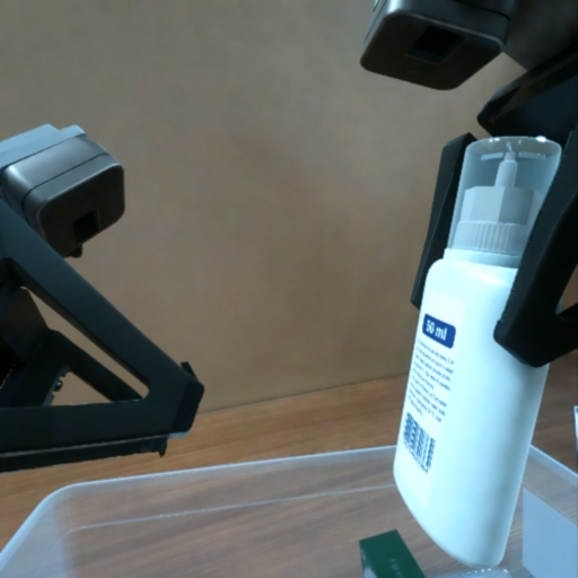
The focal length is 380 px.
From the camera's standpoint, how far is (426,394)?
0.463 feet

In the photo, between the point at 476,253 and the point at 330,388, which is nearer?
the point at 476,253

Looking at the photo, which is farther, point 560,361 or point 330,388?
point 560,361

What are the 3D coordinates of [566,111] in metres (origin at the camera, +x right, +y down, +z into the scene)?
(0.089, -0.057, 0.122)

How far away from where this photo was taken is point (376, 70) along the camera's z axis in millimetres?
152

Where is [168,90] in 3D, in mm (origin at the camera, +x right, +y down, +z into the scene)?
(-160, -264, 505)

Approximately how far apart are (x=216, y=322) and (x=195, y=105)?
0.303 m

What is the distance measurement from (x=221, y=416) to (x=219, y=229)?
0.272m

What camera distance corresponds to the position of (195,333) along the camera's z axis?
21.45 inches

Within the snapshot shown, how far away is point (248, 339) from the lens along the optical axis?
1.893 feet

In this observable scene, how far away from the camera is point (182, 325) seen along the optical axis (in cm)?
53.7

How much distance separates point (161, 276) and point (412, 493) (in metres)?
0.448

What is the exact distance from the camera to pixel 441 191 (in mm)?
170

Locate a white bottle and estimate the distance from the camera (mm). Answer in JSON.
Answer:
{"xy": [453, 471], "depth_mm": 125}

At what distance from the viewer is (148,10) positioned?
48.8 centimetres

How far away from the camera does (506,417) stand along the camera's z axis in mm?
114

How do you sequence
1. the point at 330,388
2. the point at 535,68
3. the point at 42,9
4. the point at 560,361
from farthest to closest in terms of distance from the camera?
the point at 560,361, the point at 330,388, the point at 42,9, the point at 535,68

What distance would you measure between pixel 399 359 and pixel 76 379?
1.705ft
